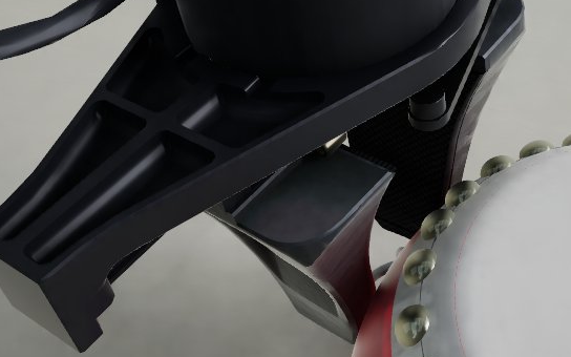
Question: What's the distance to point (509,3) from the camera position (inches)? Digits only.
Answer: 8.1

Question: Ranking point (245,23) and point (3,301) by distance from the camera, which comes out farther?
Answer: point (3,301)

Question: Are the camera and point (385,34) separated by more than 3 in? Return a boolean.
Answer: true

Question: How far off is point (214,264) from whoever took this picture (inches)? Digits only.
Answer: 12.5

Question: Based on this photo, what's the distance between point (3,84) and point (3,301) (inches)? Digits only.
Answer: 4.2

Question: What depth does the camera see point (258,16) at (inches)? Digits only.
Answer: 6.3

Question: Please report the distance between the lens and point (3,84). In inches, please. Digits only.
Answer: 14.8

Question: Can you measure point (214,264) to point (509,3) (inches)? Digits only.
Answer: 6.0

